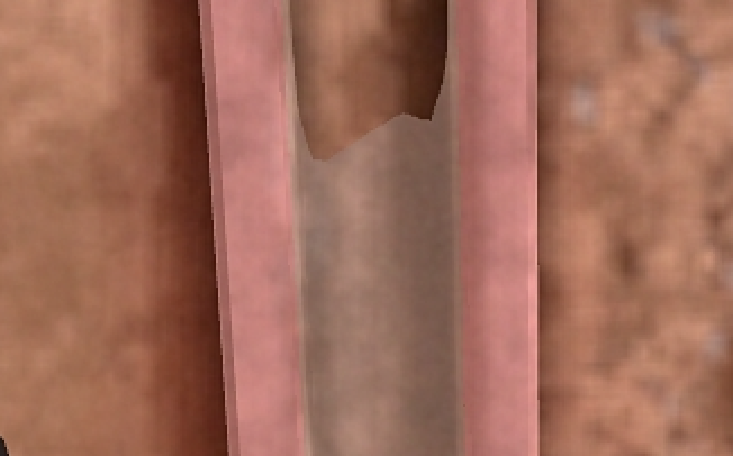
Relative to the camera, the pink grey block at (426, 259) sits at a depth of 169 mm.
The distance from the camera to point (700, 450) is 177 mm.
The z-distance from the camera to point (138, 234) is 166 mm.
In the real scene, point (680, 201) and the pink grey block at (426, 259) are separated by 41 mm, point to point.
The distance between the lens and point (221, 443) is 173 mm.
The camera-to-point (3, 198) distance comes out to 161 mm.
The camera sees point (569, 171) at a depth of 169 mm.
